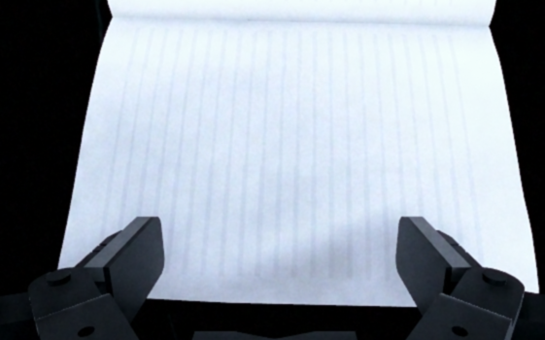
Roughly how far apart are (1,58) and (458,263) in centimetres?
24.4

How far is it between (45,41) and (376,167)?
194 mm

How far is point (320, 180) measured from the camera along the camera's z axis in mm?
161

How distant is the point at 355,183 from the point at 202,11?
125 mm

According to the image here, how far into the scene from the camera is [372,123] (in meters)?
0.168

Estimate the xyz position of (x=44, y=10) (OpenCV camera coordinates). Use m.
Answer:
(-0.131, -0.092, 0.208)

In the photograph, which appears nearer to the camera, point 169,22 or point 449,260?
point 449,260

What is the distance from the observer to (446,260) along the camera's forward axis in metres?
0.090

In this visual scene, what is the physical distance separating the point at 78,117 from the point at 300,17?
13.1 centimetres

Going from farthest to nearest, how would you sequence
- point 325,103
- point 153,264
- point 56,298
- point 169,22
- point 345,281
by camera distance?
1. point 169,22
2. point 325,103
3. point 345,281
4. point 153,264
5. point 56,298

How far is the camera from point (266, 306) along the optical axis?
0.164 m

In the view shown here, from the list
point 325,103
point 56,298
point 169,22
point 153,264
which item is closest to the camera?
point 56,298

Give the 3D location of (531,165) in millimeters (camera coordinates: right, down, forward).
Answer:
(133, -2, 175)

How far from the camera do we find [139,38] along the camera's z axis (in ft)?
0.629

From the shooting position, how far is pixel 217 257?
0.155m

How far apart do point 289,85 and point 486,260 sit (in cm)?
12.0

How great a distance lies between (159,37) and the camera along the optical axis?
192mm

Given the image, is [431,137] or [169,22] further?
[169,22]

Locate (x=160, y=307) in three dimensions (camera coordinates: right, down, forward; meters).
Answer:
(-0.052, 0.064, 0.166)

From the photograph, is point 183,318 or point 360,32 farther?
point 360,32

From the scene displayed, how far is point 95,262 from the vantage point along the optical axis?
9.3 cm

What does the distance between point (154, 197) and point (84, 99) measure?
0.246 ft

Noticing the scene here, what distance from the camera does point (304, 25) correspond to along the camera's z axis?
0.634ft
